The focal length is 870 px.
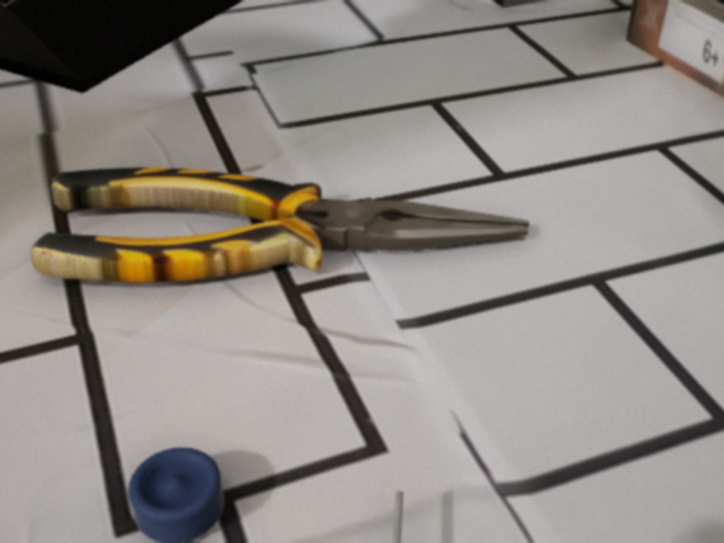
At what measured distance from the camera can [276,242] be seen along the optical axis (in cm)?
28.3

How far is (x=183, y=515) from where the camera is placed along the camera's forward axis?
20.0cm

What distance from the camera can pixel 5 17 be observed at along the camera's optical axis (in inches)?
13.84

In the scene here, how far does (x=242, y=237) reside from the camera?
282 millimetres

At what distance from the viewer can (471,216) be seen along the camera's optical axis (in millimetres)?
301

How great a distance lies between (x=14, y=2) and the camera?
344mm

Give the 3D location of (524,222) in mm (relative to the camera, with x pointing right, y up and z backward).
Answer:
(56, 17, -302)

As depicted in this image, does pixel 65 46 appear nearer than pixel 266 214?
No

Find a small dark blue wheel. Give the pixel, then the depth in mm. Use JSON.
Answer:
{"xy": [178, 490], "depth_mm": 207}

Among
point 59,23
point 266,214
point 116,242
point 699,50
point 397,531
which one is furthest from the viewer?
point 699,50

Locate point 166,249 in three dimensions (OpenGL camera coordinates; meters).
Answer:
(-0.061, 0.007, -0.276)

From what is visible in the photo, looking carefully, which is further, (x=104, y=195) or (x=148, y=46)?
(x=148, y=46)

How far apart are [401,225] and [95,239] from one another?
99mm

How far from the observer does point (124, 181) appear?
306 millimetres

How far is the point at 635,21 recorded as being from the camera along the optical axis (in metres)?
0.427

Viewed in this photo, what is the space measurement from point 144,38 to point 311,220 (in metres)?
0.174

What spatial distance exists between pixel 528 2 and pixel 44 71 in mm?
253
